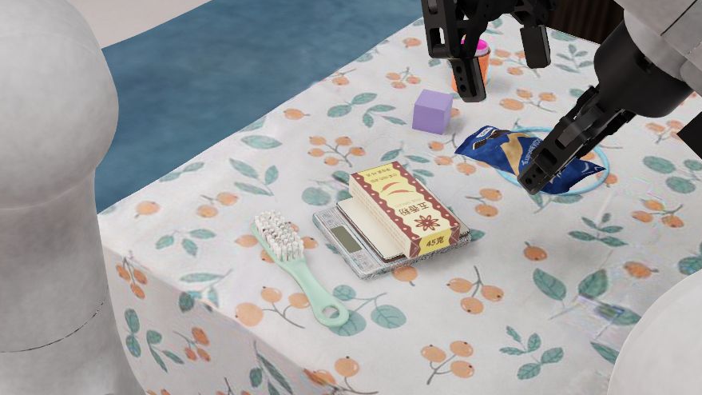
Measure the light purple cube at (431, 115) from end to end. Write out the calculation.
Actual span ≈ 5.0 cm
Edge pixels: (428, 132), (436, 91)
Span in pixels = √((436 - 428)² + (132 - 91)²) = 42 px
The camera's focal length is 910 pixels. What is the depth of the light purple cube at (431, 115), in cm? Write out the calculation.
Depth = focal length · actual span / span in pixels = 910 · 5.0 / 42 = 108.3 cm
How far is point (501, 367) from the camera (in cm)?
78.0
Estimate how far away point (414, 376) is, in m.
0.770
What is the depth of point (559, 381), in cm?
76.8
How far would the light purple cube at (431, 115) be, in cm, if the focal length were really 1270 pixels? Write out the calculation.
Depth = focal length · actual span / span in pixels = 1270 · 5.0 / 42 = 151.2 cm
